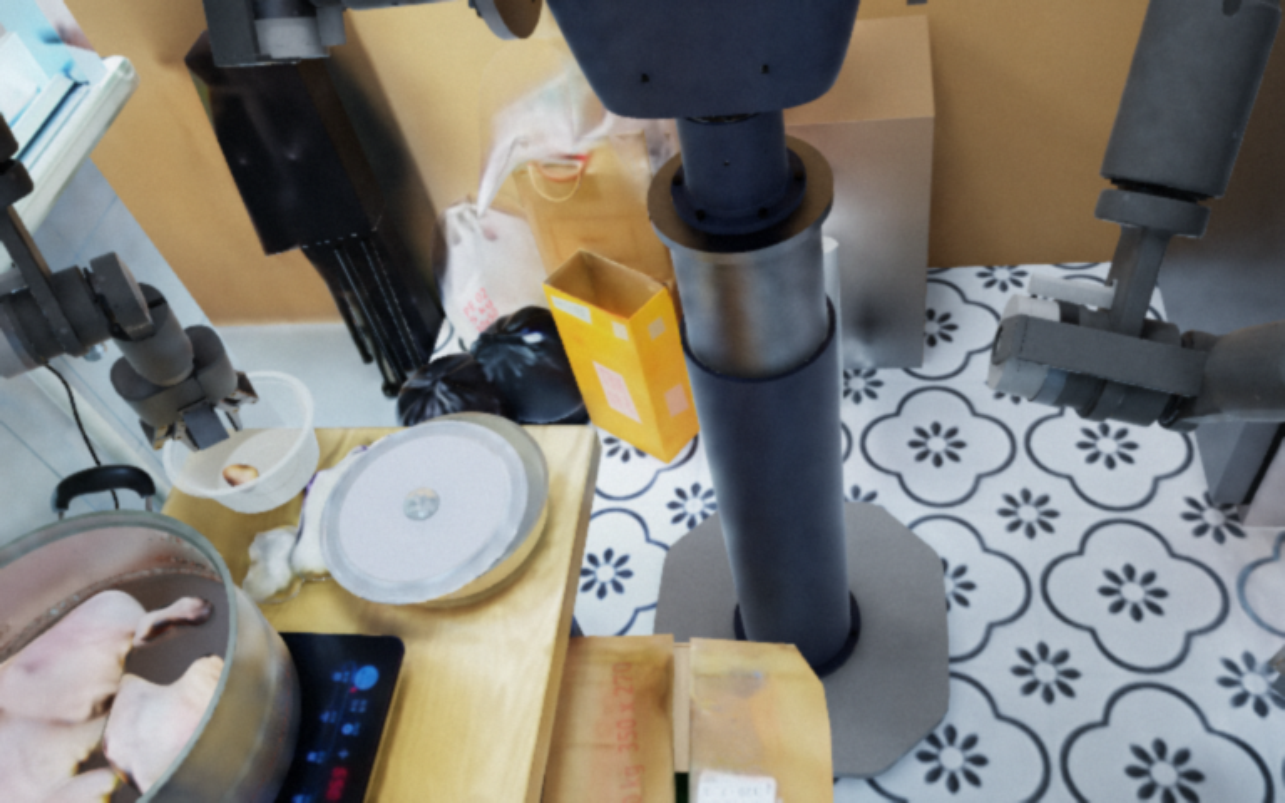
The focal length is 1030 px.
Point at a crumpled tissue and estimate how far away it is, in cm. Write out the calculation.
Position in the image: (278, 581)
Edge pixels: (267, 532), (274, 602)
Size in pixels = sqrt((274 - 267)**2 + (602 - 532)**2) = 70 px
Physical size ~ 7.8 cm
Depth = focal length * physical size / size in pixels = 1030 * 7.8 / 70 = 114.8 cm
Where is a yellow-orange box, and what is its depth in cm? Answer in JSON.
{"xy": [623, 350], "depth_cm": 181.2}
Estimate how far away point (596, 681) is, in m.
1.109
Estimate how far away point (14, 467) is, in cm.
101.7
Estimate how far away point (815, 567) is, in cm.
144.8
